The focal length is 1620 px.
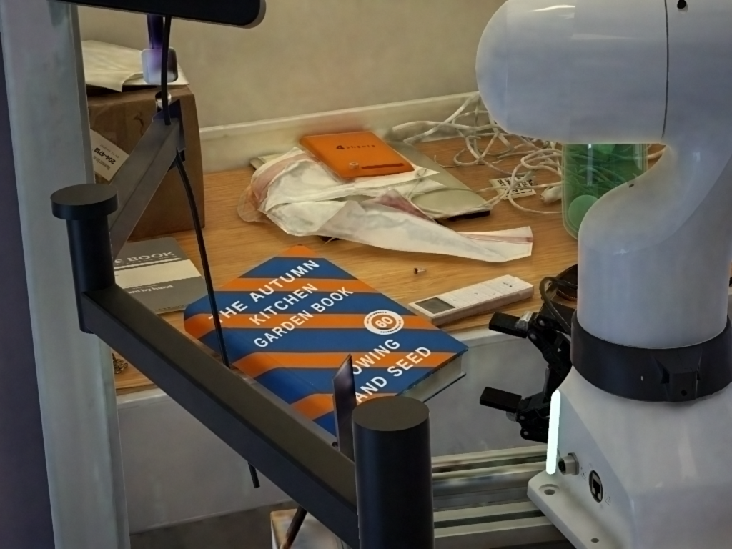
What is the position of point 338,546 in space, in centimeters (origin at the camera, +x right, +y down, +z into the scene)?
(-2.1, 21.1, 125.9)

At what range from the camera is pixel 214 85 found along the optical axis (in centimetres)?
210.3

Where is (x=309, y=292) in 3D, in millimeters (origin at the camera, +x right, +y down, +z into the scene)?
(-56, 18, 1600)

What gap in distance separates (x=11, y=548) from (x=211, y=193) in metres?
0.727

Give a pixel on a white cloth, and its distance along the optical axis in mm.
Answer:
[389, 228], 1811 mm

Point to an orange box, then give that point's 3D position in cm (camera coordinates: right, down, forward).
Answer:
(354, 156), at (-1.5, -15.0, 205.5)

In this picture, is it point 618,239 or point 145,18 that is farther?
point 145,18

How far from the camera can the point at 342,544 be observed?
1248 mm

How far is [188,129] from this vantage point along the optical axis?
1.866 meters

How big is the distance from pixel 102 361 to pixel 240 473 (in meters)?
0.261

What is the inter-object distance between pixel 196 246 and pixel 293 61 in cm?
37.2

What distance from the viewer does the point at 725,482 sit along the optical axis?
1134mm

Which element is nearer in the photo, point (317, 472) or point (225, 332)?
point (317, 472)

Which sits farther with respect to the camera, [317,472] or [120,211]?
[120,211]

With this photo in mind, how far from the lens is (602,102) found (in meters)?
1.099

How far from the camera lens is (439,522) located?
1226 mm

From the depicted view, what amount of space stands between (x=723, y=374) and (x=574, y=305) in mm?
491

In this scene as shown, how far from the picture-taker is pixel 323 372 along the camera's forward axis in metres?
1.507

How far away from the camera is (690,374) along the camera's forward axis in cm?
114.9

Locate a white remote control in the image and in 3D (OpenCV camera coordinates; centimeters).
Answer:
(452, 306), at (8.8, 3.2, 163.6)
